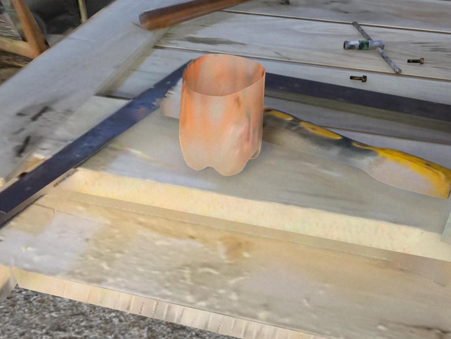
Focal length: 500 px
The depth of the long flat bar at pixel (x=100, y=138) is 59.5 cm.
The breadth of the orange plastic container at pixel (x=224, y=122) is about 8.7 cm.
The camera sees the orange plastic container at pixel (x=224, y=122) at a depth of 49.0 cm.
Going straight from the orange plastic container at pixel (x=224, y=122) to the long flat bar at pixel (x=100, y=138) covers 18.2 cm.
